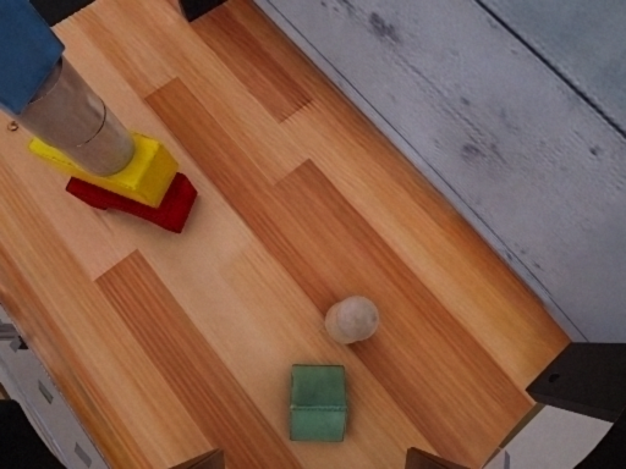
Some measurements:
Which one's nearer, the green triangular block at (316, 410) or the plain wooden cylinder at (106, 148)? Format: JSON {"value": "plain wooden cylinder"}
Which one's nearer, the spot at (309, 424) or the spot at (218, 153)? Format: JSON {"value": "spot at (309, 424)"}
Which one's nearer, the plain wooden toy at (356, 319) or the red arch block at (177, 204)? Format: JSON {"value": "plain wooden toy"}
Which one's nearer, the spot at (253, 360) or the spot at (592, 389)? Format: JSON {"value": "spot at (592, 389)"}
Which one's nearer, the yellow block at (132, 181) or the spot at (264, 169)? Format: JSON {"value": "yellow block at (132, 181)"}
